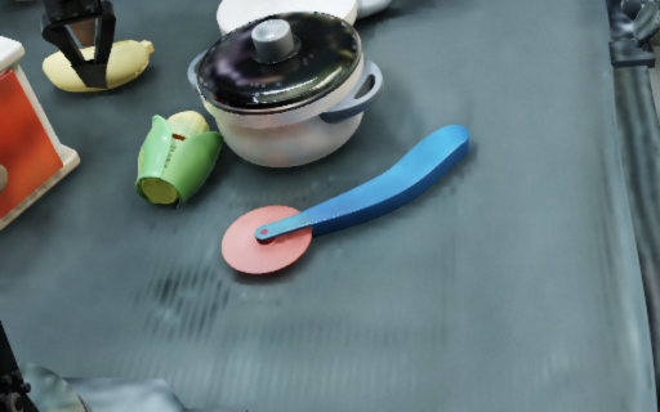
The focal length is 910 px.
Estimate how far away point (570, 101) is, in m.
0.634
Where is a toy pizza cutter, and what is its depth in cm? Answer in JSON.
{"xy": [282, 234], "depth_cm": 58.3}
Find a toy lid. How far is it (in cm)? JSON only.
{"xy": [302, 43], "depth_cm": 62.6}
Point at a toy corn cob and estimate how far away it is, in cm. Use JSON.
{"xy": [177, 161], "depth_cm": 62.1}
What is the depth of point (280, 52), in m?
0.614
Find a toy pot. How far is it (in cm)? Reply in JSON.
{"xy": [254, 134], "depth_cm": 61.4}
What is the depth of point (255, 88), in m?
0.600
